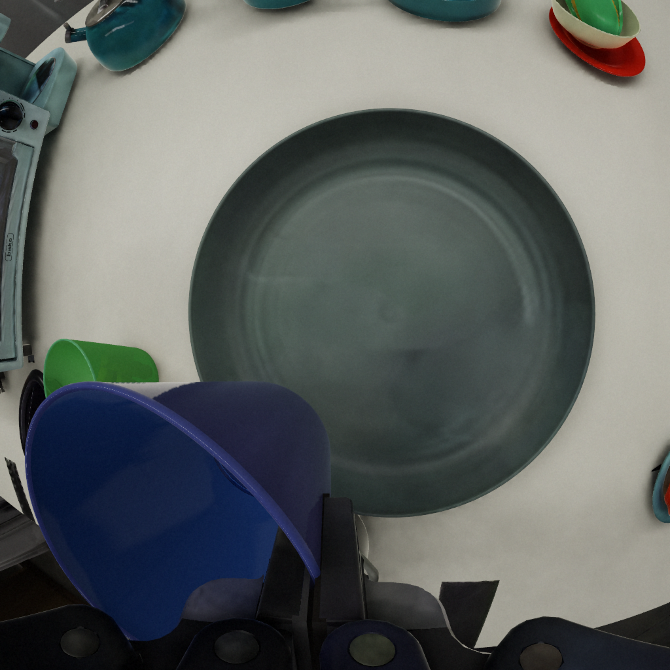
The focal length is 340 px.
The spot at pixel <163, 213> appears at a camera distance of 25.3 centimeters.
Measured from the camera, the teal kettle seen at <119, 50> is 22.3 centimeters away.
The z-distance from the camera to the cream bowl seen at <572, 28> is 14.3 centimeters.
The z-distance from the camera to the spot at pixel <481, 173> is 18.7 centimeters.
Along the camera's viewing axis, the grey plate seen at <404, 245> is 20.8 centimeters out.
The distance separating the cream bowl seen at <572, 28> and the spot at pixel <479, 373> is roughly 28.7 centimeters.
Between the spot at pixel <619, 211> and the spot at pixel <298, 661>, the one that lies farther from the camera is the spot at pixel <619, 211>.
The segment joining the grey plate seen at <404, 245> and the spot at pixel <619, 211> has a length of 16.9 centimeters.
